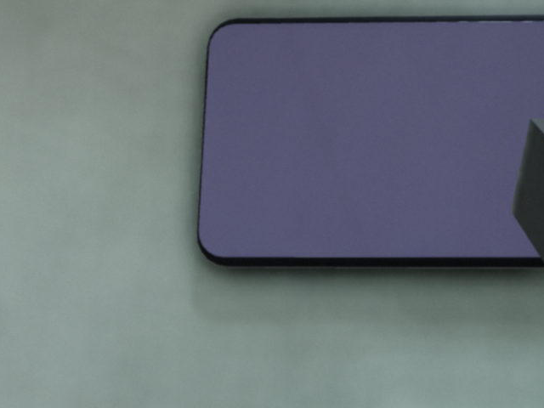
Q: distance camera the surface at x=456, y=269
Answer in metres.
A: Approximately 0.205 metres
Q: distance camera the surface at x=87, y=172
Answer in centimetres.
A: Approximately 22.1 centimetres
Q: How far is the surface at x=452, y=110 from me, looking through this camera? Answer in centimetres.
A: Approximately 20.0 centimetres
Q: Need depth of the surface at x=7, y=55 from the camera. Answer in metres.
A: Approximately 0.229 metres
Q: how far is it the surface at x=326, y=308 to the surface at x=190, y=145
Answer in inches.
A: Approximately 2.4 inches
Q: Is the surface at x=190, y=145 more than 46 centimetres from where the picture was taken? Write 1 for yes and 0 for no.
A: 0
